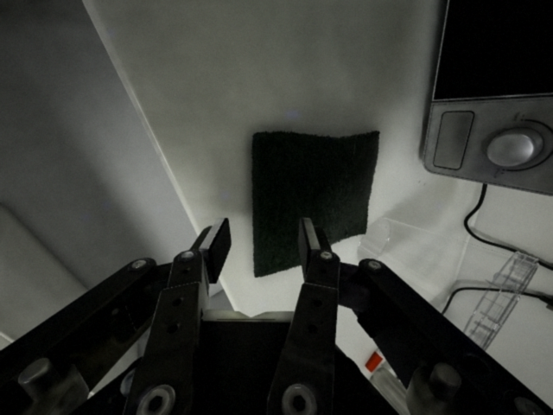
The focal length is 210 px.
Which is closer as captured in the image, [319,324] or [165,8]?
[319,324]

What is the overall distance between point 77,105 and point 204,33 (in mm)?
215

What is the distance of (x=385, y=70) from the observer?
0.638ft

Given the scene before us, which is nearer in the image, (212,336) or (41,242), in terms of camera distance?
(212,336)

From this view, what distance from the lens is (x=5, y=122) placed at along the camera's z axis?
209 millimetres

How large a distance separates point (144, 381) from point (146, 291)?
0.050m

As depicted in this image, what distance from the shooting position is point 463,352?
0.054 m

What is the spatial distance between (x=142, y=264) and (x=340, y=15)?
8.01 inches

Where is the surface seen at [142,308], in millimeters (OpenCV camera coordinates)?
(-56, 42, 87)

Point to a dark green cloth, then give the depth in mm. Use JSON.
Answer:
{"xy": [318, 171], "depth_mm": 164}

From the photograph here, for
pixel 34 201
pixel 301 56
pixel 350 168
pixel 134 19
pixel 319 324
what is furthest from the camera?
pixel 34 201

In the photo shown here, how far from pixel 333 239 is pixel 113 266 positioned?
1.026ft

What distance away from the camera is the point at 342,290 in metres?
0.088

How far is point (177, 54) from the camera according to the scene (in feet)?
0.366

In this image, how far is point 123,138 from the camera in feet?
0.857

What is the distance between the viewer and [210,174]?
14.2 centimetres

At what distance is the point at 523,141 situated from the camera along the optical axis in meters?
0.171

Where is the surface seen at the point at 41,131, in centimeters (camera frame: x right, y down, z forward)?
(-25.1, -8.1, 22.4)
